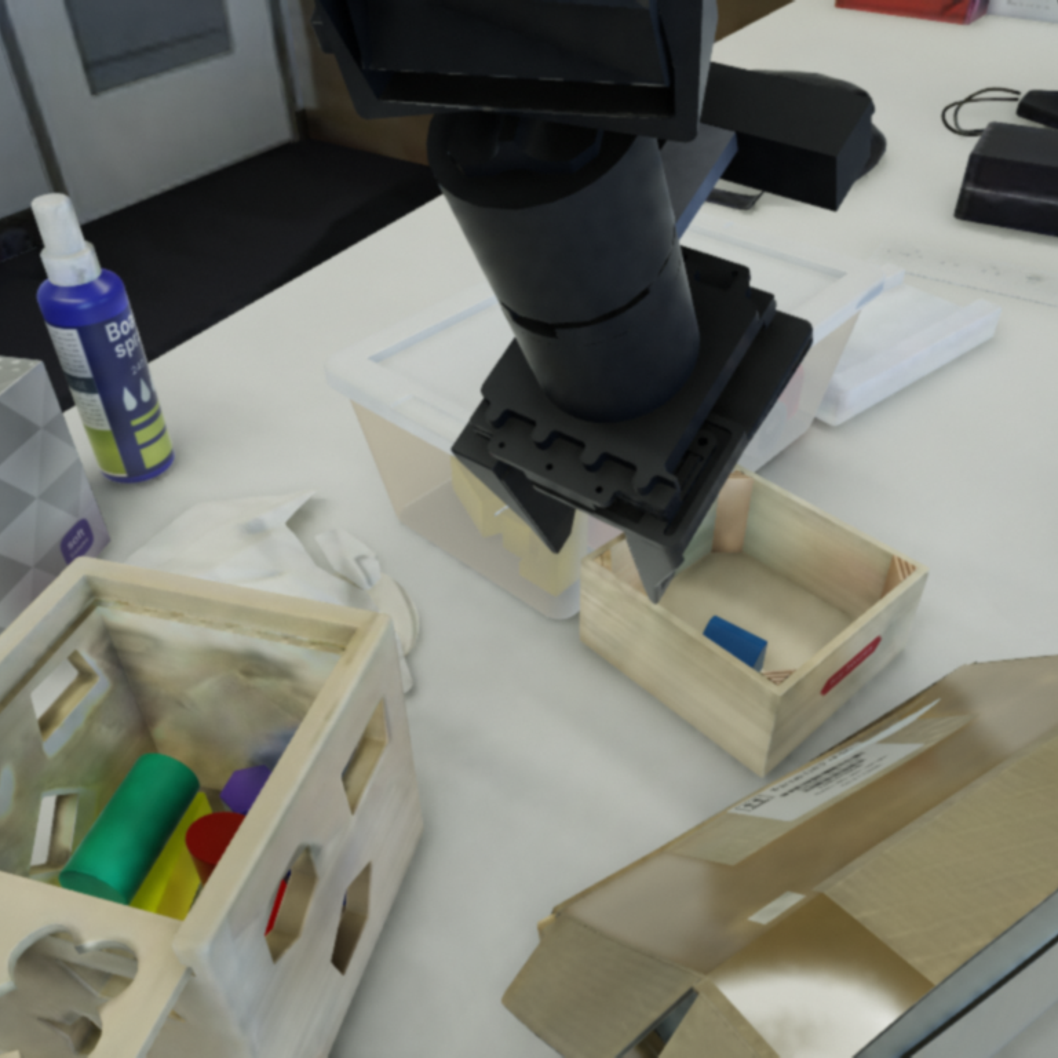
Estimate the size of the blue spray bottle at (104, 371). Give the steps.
Physical span ≈ 14.0 cm
Edges: (78, 285), (138, 482)
Span in the image = √((138 − 78)² + (482 − 285)²) = 206 px
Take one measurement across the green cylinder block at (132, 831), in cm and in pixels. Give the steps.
Physical span ≈ 2.9 cm
Edges: (102, 812), (162, 850)
Span in the image = √((162 − 102)² + (850 − 812)²) = 71 px
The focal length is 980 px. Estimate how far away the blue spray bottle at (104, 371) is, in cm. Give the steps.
Depth = focal length × physical span / span in the image = 980 × 14.0 / 206 = 66.6 cm
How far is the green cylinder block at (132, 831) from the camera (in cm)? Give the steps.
Depth = focal length × physical span / span in the image = 980 × 2.9 / 71 = 40.0 cm
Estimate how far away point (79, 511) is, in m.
0.594
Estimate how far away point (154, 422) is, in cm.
66.3
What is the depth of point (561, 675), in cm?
54.0
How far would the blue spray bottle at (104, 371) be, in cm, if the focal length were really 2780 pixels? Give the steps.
Depth = focal length × physical span / span in the image = 2780 × 14.0 / 206 = 188.9 cm
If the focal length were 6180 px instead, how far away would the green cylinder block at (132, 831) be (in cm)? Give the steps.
Depth = focal length × physical span / span in the image = 6180 × 2.9 / 71 = 252.4 cm
